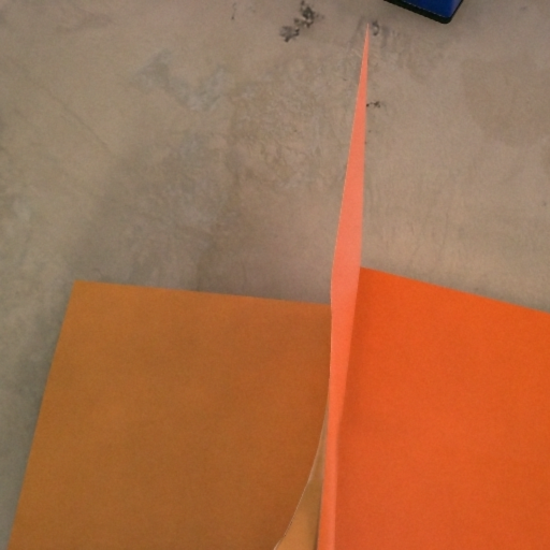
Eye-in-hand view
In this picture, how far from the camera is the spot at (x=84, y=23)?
I'd say 376 millimetres.
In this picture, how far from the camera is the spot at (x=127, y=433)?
I'd say 286 millimetres.
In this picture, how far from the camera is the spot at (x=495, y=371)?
I'd say 260 millimetres.
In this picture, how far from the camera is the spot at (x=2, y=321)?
I'd say 314 millimetres.
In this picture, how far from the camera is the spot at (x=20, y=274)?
I'd say 322 millimetres.
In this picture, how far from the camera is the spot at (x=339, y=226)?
I'd say 123 millimetres.
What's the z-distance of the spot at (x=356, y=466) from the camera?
231 millimetres from the camera.
